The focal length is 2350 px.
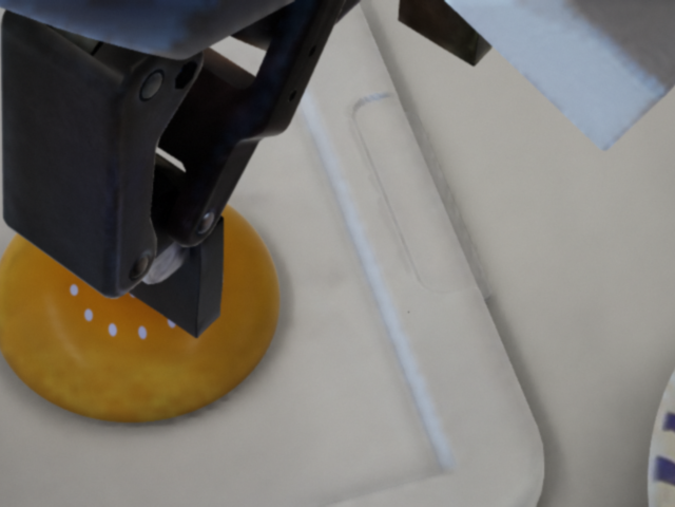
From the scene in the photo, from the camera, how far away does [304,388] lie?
575mm

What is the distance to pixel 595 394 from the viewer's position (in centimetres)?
58.1

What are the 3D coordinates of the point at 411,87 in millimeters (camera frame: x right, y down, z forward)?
(20, -45, 638)

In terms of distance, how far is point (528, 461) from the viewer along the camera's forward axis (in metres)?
0.557

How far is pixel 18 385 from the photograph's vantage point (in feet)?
1.886

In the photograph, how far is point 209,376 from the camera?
566 mm

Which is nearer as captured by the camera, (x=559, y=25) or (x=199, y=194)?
(x=559, y=25)

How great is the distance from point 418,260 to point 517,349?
3.3cm

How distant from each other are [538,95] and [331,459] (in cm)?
13.1

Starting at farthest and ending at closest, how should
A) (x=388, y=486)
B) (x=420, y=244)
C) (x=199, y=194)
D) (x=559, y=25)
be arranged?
(x=420, y=244) → (x=388, y=486) → (x=199, y=194) → (x=559, y=25)

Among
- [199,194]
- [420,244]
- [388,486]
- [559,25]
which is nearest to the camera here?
[559,25]

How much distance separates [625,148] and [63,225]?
24.4 cm

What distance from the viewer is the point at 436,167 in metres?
0.620

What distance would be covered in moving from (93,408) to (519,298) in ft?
0.371

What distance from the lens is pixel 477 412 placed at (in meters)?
0.565

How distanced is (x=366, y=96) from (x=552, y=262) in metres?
0.067

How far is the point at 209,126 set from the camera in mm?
431

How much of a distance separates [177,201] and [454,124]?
20.6 cm

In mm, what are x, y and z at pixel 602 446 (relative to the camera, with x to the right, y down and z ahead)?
(65, 47, 573)

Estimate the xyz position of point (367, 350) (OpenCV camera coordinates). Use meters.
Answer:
(0.007, 0.024, 0.582)

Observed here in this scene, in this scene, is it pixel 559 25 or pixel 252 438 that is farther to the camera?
pixel 252 438

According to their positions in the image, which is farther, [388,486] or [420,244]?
[420,244]

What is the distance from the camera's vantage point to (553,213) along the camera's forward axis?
2.014 feet
